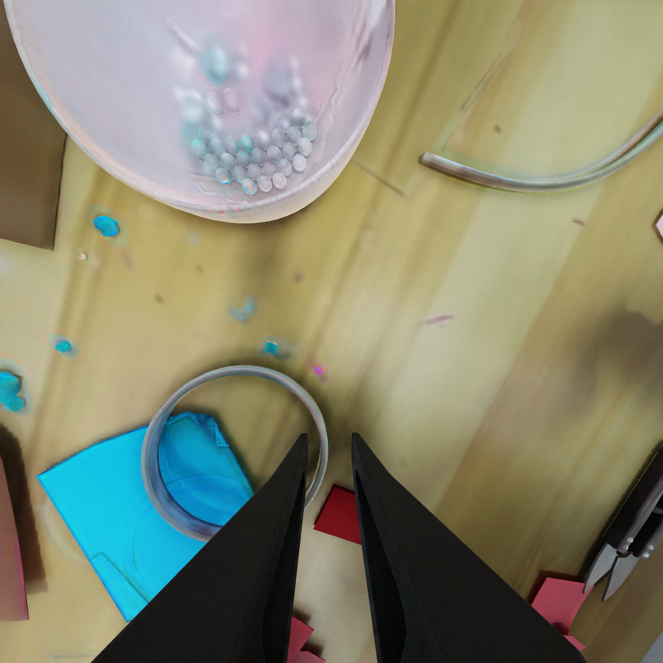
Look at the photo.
you're the gripper. is the grey cable at 485,180 less than 8 cm from your fingertips? Answer yes or no. -> no
how far from the spot at 307,168 are the gripper tips right now
Use cm. -> 12.7 cm
to point at the spot at 212,9 how must the gripper move in left right and up down
Use cm. -> 4.0 cm left, 17.1 cm up
How far apart sideways are the gripper tips and the spot at 250,129, and in what direction in cm? -> 3.2 cm left
Please report the distance between the lens and the spot at 212,9. Use cm. -> 6.9 cm
Distance from the jaw tips to the spot at 250,129 along the approach axis in cm? -> 2.3 cm
